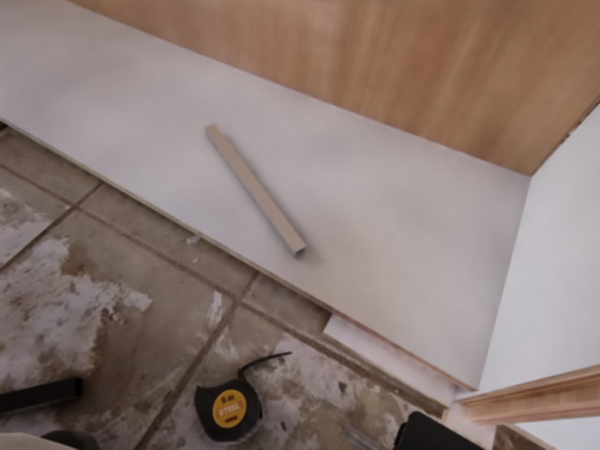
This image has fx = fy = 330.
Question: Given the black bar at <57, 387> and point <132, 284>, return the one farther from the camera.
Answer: point <132, 284>

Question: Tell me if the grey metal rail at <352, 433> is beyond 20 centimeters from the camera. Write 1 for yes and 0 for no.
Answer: 1

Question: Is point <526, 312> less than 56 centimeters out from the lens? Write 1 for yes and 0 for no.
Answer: 1

